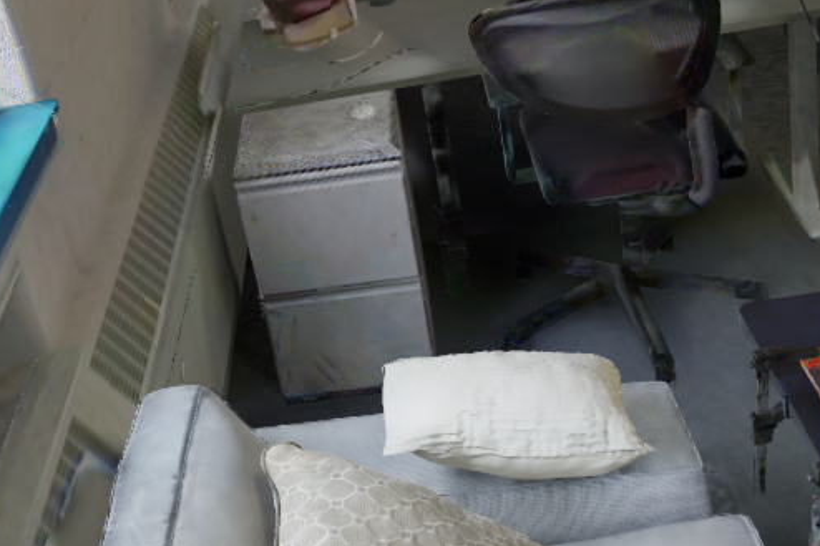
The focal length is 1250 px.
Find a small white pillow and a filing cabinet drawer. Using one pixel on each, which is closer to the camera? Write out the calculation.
Small white pillow: at (488, 409), depth ≈ 197.4 cm
Filing cabinet drawer: at (287, 218), depth ≈ 285.5 cm
Compare the depths: 197.4 < 285.5
Closer: small white pillow
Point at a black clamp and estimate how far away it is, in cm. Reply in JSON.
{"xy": [769, 420], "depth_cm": 178.0}
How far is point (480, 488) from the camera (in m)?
2.028
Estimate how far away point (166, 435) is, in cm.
181.5
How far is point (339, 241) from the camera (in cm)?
287.9
